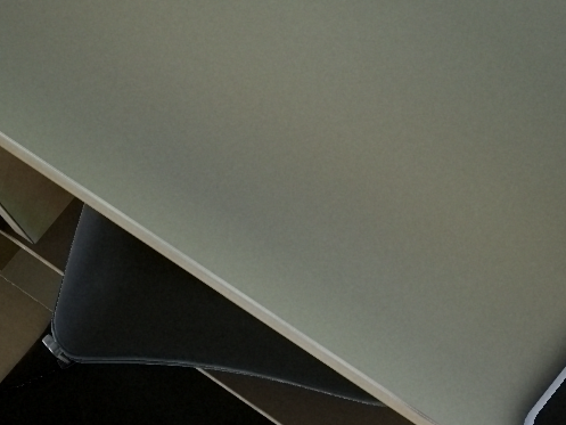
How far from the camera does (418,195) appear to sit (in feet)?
0.794

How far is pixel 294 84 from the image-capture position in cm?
25.3

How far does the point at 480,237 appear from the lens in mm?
239

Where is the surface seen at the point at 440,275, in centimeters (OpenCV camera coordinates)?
(5.0, 2.0, 23.3)

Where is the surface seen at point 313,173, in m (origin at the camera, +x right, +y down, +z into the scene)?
(0.010, -0.013, 0.242)

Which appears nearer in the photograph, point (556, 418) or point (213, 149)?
point (556, 418)

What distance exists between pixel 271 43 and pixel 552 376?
14.4cm

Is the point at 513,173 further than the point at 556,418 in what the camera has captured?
Yes

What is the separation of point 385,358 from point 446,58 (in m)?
0.110

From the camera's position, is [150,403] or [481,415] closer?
[481,415]

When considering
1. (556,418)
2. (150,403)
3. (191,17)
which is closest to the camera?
(556,418)

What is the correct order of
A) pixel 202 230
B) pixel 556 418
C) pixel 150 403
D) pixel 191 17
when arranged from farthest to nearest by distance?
1. pixel 150 403
2. pixel 191 17
3. pixel 202 230
4. pixel 556 418

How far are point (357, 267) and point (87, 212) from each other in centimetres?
24.2

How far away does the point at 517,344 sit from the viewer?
0.746 feet

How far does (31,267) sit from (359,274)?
83.3 cm

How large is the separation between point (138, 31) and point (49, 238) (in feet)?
0.953

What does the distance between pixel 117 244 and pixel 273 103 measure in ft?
0.549

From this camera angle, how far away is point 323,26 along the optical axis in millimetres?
262

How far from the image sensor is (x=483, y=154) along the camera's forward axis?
0.817 feet

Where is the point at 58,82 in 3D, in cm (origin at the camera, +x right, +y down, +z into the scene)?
(-7.5, -4.4, 24.7)

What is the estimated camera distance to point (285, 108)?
250mm

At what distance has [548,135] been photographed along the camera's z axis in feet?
0.832

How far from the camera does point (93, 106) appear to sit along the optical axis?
9.63 inches
